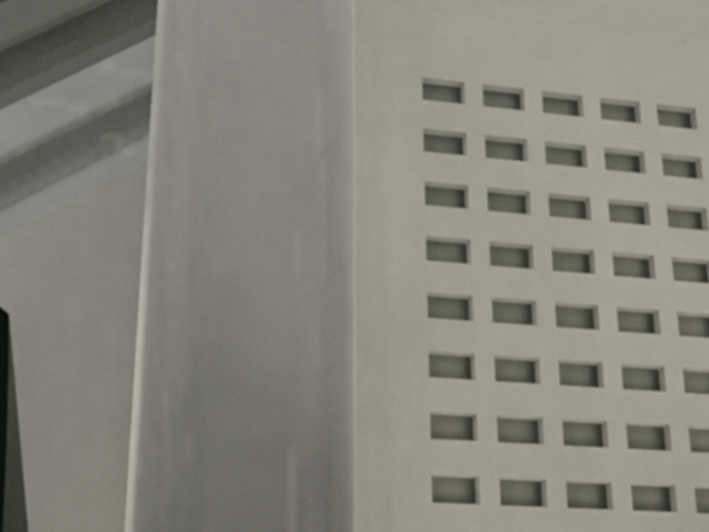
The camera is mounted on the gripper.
Let me know the depth of the point at (x=608, y=527). I need it in centimeters. Answer in a sentence. The camera sees the point at (x=608, y=527) at a depth of 20.1 cm.
Depth to the point at (x=129, y=488), please. I need it in centimeters. Answer in a sentence. Seen from the camera, the point at (x=129, y=488) lies at a depth of 8.8 cm.
Which is farther away in this picture, the point at (x=628, y=306) or the point at (x=245, y=459)? Answer in a sentence. For the point at (x=628, y=306) versus the point at (x=245, y=459), the deeper object is the point at (x=628, y=306).
Depth reading at the point at (x=667, y=333), in centimeters? Answer in a sentence. The photo places the point at (x=667, y=333) at a depth of 21.7 cm.
